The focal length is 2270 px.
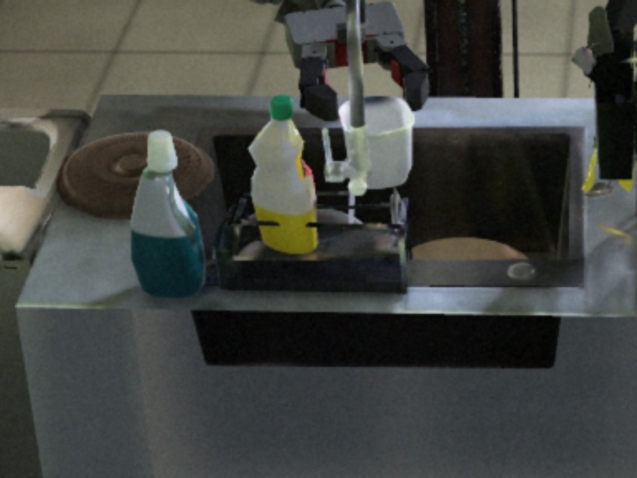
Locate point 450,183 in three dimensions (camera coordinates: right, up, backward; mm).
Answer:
(216, 91, -3726)

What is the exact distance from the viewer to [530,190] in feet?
12.190

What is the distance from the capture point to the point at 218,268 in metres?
3.316

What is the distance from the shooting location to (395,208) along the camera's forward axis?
3.247m

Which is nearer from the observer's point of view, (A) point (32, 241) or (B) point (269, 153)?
(B) point (269, 153)

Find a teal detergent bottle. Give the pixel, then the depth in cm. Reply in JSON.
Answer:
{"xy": [163, 258], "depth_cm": 327.2}

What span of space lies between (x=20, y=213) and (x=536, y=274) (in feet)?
2.657

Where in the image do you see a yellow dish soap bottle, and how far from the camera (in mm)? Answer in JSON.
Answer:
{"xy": [281, 188], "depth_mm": 3230}

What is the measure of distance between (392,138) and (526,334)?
1.246ft

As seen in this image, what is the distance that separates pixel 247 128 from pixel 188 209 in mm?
503

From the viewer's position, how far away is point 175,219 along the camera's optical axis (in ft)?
10.641

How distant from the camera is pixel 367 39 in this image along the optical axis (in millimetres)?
3512

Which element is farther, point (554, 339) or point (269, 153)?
point (554, 339)

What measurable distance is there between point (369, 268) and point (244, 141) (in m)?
0.501

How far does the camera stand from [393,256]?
3.262 metres

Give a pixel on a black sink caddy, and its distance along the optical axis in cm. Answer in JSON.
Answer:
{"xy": [266, 269], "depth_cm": 333.5}

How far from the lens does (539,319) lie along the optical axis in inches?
134.53

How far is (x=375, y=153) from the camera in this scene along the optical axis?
331.8 centimetres

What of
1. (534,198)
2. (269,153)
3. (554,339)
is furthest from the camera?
(534,198)

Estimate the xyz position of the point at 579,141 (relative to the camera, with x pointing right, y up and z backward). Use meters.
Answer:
(0.419, 0.156, -3.640)
